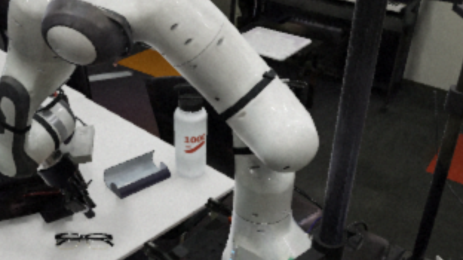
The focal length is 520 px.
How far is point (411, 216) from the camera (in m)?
2.659
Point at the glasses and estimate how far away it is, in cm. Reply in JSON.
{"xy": [67, 244], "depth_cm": 123.3}
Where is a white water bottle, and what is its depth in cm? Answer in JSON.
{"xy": [190, 158], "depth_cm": 148.3}
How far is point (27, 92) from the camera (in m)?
0.847
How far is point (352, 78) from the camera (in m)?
0.483
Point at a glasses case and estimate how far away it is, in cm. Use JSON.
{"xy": [113, 179], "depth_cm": 147.7}
